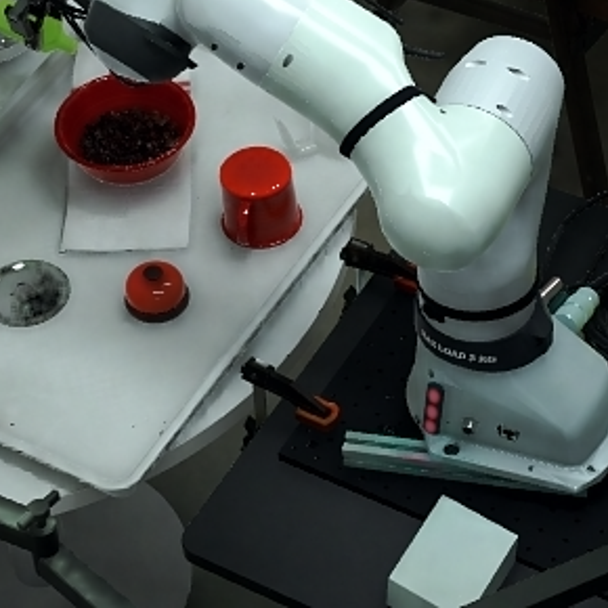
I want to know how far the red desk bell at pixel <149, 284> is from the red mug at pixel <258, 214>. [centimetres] 15
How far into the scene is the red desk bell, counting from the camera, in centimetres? 268
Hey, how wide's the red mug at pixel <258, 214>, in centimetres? 8
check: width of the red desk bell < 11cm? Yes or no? Yes
